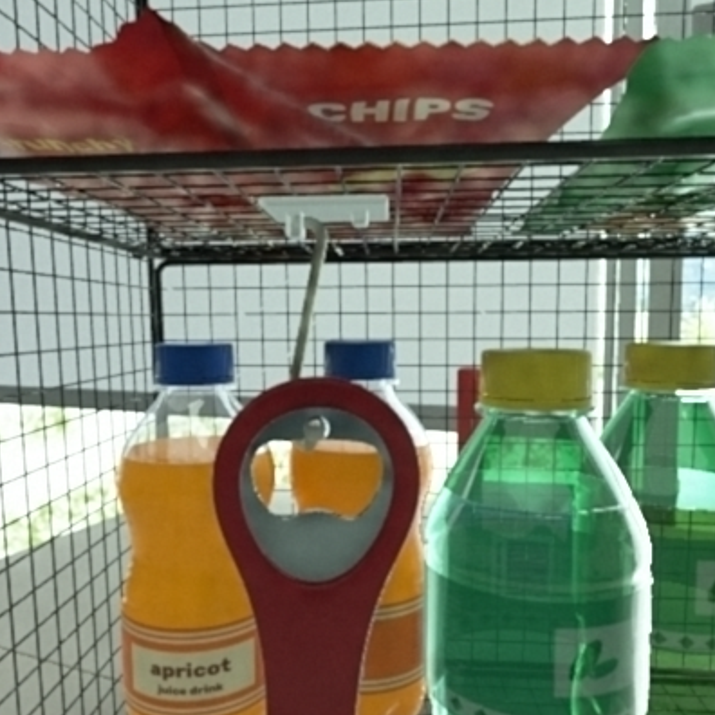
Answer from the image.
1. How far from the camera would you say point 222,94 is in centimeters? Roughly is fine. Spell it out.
twelve centimetres
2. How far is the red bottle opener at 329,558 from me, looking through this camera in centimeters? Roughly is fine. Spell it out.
fifteen centimetres
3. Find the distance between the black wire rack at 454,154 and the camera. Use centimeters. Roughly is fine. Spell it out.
twelve centimetres
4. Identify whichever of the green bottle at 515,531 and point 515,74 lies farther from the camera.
the green bottle at 515,531
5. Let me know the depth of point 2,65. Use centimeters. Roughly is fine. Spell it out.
ten centimetres
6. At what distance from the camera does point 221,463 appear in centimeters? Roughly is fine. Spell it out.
fourteen centimetres
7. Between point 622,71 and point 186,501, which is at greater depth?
point 186,501
